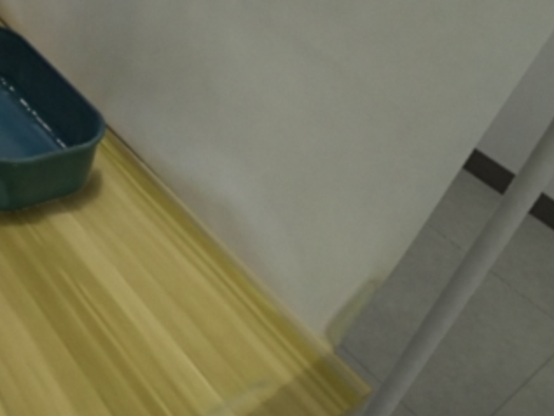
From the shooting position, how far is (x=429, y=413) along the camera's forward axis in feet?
5.35

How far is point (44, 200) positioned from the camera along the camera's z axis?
1.978 ft

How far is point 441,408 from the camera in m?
1.66

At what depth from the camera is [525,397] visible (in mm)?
1771

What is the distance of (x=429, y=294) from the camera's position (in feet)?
6.34

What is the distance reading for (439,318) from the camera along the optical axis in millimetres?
708
